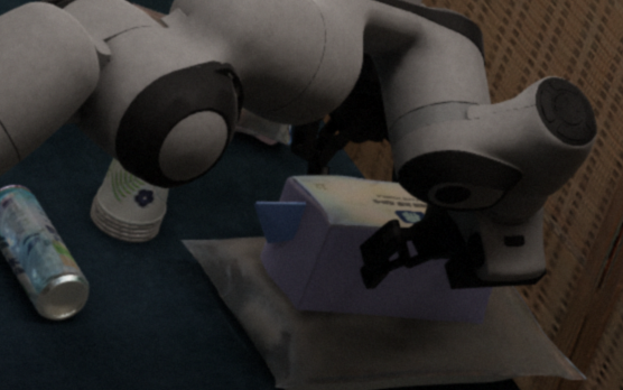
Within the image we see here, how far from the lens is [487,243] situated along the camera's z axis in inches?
158.44

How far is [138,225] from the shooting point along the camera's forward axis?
4.32 metres

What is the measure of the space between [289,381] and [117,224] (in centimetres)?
27.4

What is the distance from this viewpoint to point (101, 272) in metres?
4.27

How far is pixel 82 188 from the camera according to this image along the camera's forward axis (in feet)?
14.37

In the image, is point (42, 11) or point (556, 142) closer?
point (42, 11)

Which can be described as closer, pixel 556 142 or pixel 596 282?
pixel 556 142

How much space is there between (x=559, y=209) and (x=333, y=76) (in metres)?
1.09

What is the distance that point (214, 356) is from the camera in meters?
4.21

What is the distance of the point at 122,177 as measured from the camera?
4.30 meters

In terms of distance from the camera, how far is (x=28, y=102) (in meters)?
3.56

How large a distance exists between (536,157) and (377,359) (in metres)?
0.36

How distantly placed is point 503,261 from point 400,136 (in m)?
0.17

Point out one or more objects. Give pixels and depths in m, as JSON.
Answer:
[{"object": "light blue drink can", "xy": [62, 289], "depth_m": 4.173}, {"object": "grey frosted bag", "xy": [324, 361], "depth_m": 4.182}]

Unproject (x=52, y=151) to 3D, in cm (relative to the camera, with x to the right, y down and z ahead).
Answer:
(-25.9, -4.3, 441.8)

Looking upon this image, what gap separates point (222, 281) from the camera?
4.28 metres

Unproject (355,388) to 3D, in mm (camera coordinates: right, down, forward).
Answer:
(42, 184, 4200)
